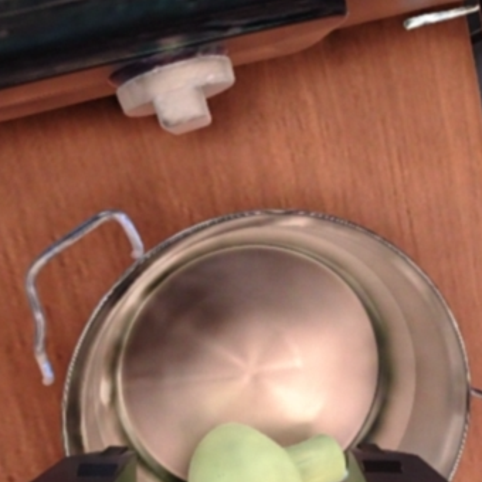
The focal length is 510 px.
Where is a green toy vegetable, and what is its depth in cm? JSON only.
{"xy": [244, 478], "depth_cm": 12.2}
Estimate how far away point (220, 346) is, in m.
0.146
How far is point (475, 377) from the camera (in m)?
0.169
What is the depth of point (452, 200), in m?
0.159
